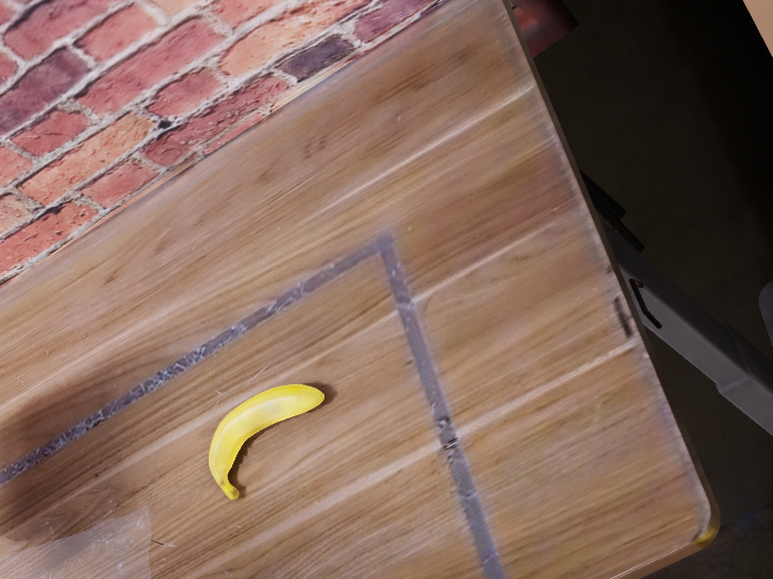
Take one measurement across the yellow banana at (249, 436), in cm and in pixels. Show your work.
True size: about 14.2 cm
Edge pixels: (214, 476), (296, 384)
Size in pixels = sqrt((296 - 214)^2 + (476 - 384)^2) = 123 px
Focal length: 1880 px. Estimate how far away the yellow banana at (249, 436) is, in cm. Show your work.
Distance from the camera = focal length * true size / size in pixels = 1880 * 14.2 / 123 = 217.0 cm
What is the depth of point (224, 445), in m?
2.109
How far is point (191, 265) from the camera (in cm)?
228.3
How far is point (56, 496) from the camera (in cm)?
227.4
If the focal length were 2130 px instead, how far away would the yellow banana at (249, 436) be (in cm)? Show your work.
Distance from the camera = focal length * true size / size in pixels = 2130 * 14.2 / 123 = 245.9 cm
